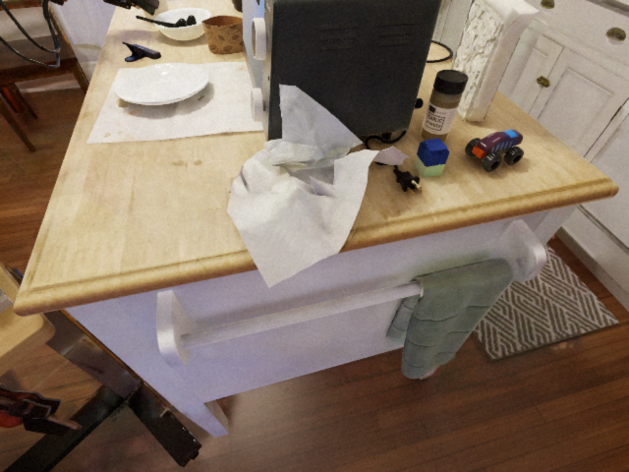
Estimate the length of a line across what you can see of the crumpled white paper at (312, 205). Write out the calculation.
True size ≈ 15.8 cm
Opposite edges: (244, 164), (350, 228)
Size in the image = √((350 − 244)² + (228 − 164)²) = 124 px
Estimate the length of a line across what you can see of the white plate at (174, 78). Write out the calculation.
True size ≈ 17.1 cm
Opposite edges: (113, 90), (209, 78)
Size in the image = √((209 − 113)² + (90 − 78)²) = 97 px
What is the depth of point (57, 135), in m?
2.10
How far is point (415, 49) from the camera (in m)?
0.45
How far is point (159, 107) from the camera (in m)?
0.61
